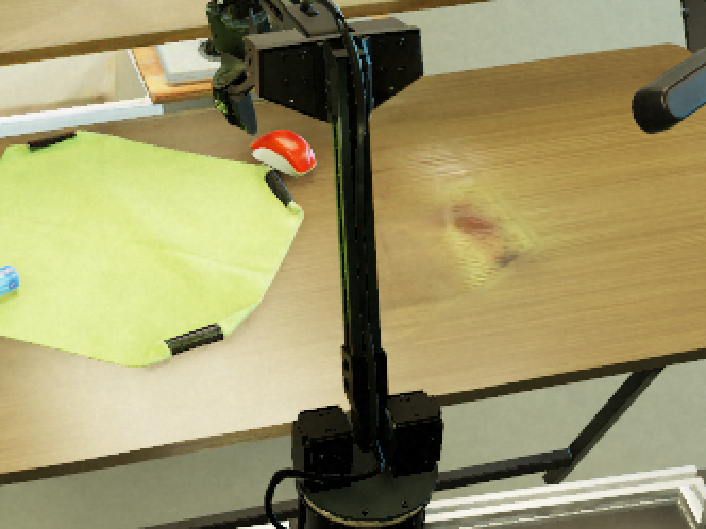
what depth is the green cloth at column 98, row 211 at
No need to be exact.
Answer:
1.6 metres
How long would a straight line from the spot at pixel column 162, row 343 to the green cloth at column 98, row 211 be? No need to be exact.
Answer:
0.2 metres
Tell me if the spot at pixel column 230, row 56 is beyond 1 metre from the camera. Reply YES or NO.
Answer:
YES
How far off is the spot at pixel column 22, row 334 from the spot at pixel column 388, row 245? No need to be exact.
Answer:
0.3 metres
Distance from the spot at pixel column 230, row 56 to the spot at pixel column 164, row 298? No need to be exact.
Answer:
0.2 metres
